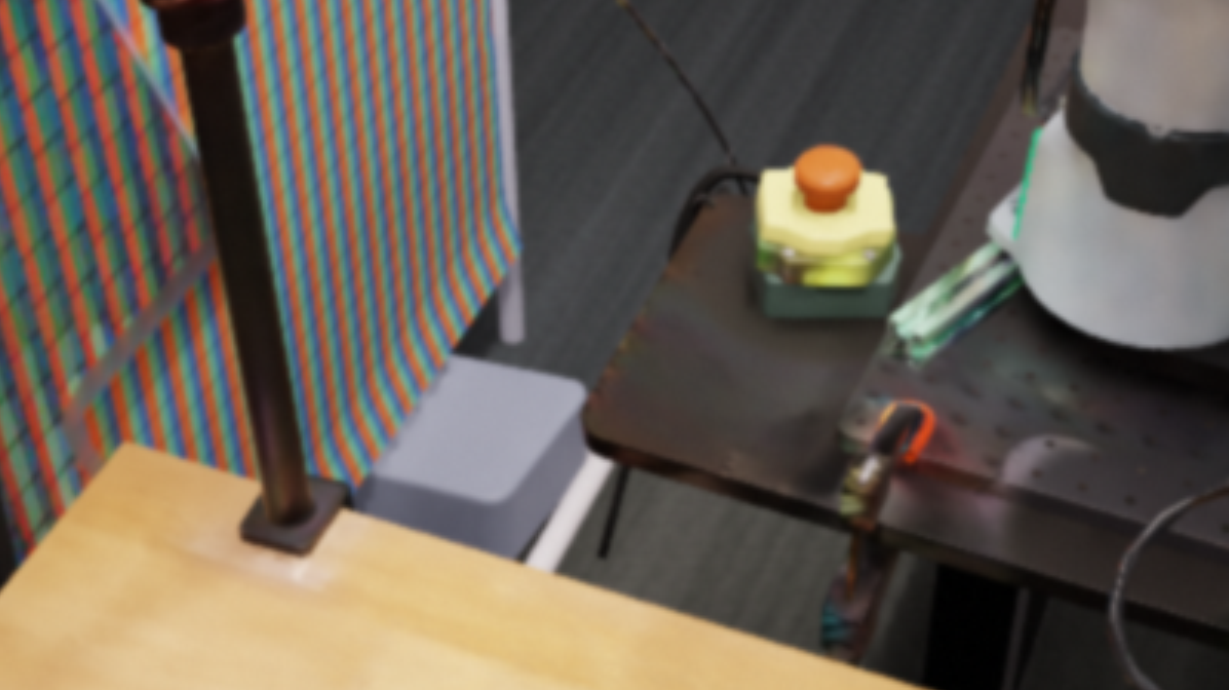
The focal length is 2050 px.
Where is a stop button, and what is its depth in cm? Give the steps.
Pixel: (842, 269)
Edges: (825, 148), (825, 316)
Span in pixels = 316 - 148 = 168 px
Actual span ≈ 10.3 cm
Depth = focal length * actual span / span in pixels = 2050 * 10.3 / 168 = 125.7 cm
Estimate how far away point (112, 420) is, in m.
1.678
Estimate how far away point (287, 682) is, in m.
1.049
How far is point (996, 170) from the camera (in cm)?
134.4
